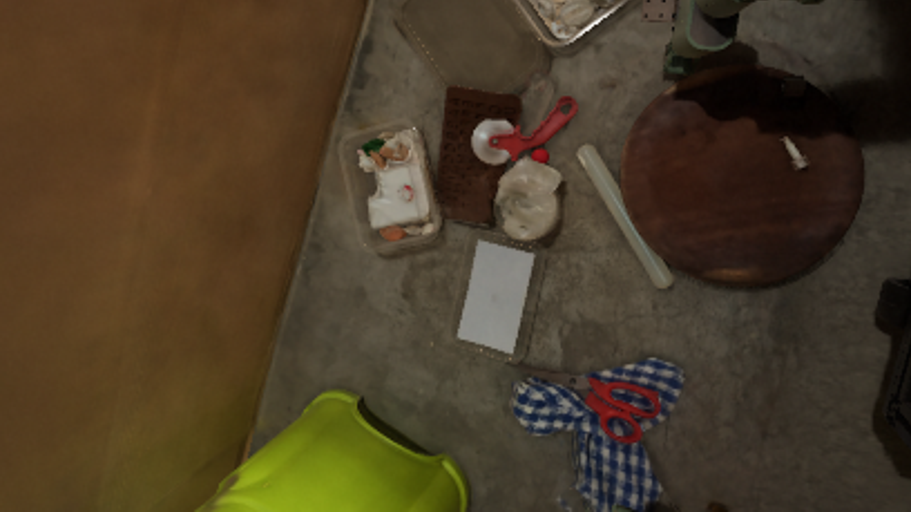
* **estimated width of the round wooden board near (746,215):** 278 mm.
* **the white paper card near (496,269) real width:** 89 mm.
* **point-to-point distance the red pizza cutter near (505,144)–the white paper card near (496,269):** 193 mm.
